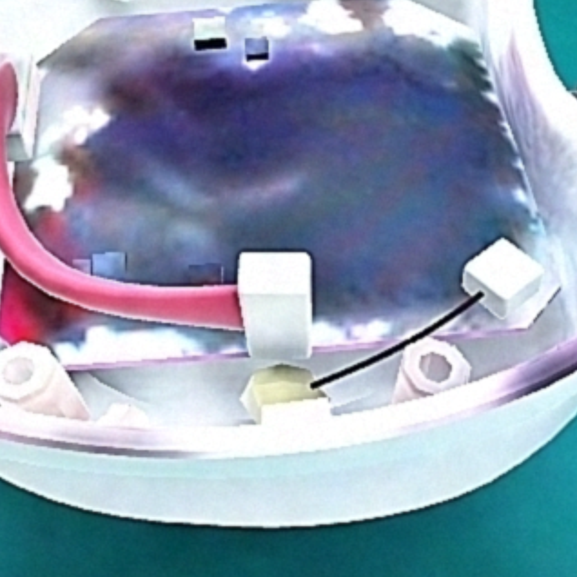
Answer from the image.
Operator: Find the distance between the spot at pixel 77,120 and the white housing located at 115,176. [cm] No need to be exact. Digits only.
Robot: 1
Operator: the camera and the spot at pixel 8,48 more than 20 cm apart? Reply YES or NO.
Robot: NO
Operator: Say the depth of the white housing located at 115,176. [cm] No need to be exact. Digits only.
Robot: 9
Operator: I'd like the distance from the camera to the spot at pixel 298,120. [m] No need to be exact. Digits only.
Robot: 0.10
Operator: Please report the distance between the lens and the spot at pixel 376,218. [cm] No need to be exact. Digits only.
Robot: 9
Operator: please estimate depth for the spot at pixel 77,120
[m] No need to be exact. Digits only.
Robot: 0.10
